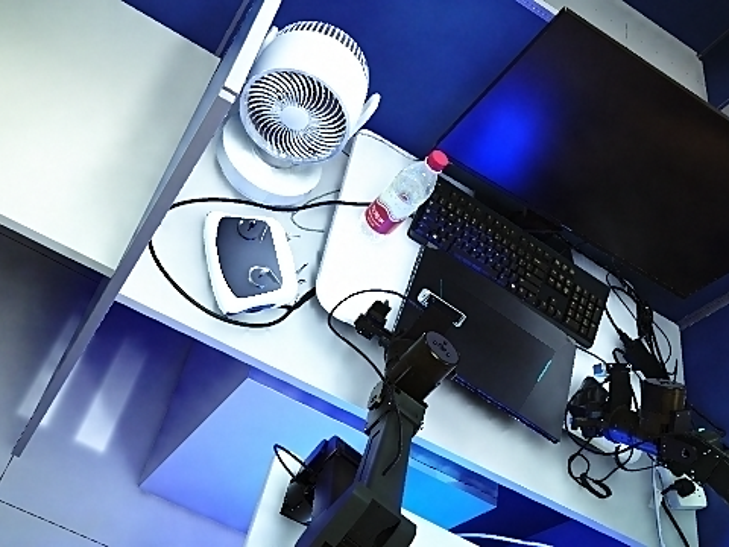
Query: Which sits further from the lens, the surface at (96, 374) or the white fan located at (319, 105)?
Result: the surface at (96, 374)
Query: Which is nearer to the camera, would you say: the surface at (104, 363) or the clear water bottle located at (395, 195)?
Result: the clear water bottle located at (395, 195)
Query: Compute the depth of the black computer monitor located at (611, 126) in camera coordinates.
Result: 1.39 m
Query: What depth does the camera see the surface at (81, 119) at?
Result: 1.37 m
Query: Say which is nearer to the lens: the surface at (649, 509) or the surface at (277, 63).
Result: the surface at (277, 63)
Query: Depth to the surface at (684, 280), please.
Result: 1.64 m
